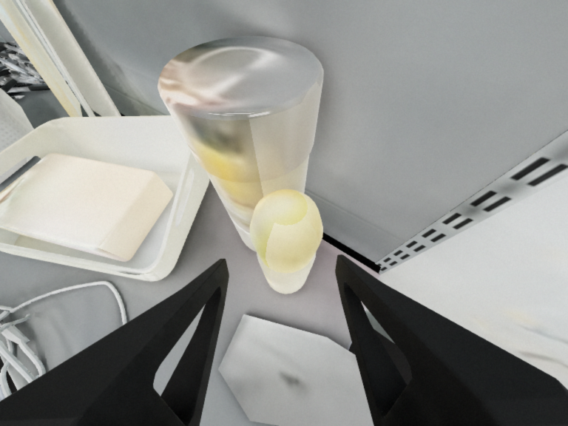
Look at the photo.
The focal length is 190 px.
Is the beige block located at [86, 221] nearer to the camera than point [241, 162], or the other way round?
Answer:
point [241, 162]
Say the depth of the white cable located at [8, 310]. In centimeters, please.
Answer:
19.8cm
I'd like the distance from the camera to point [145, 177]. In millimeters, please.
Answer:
238mm
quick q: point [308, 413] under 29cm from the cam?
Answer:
yep
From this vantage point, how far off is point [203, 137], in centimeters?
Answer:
8.9cm
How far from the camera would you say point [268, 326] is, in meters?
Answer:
0.191m
